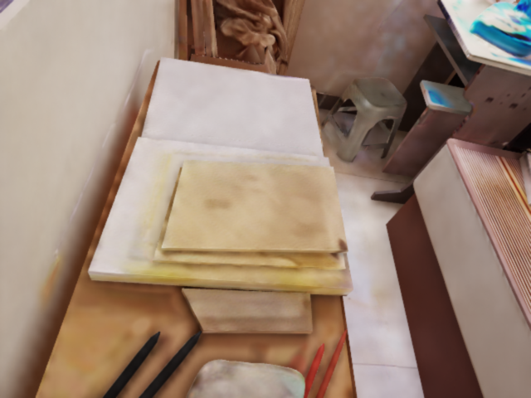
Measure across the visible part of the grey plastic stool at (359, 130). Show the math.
Real size ≈ 39.5 cm
Edge pixels: (339, 158), (393, 85)
Size in pixels = √((393 - 339)² + (158 - 85)²) = 91 px
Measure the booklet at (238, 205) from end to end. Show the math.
Real size ≈ 21.1 cm
Edge pixels: (172, 205), (340, 207)
Size in pixels = √((340 - 172)² + (207 - 205)²) = 168 px
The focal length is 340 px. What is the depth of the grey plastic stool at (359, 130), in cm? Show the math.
Depth = focal length × real size / size in pixels = 340 × 39.5 / 91 = 147.6 cm
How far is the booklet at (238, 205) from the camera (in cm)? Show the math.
Depth = focal length × real size / size in pixels = 340 × 21.1 / 168 = 42.7 cm
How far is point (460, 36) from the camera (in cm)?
100.3
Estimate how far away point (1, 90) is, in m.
0.238
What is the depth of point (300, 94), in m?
0.622
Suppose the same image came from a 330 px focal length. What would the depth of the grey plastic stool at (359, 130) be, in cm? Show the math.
Depth = focal length × real size / size in pixels = 330 × 39.5 / 91 = 143.2 cm
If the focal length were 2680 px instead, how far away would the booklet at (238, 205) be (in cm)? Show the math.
Depth = focal length × real size / size in pixels = 2680 × 21.1 / 168 = 336.6 cm
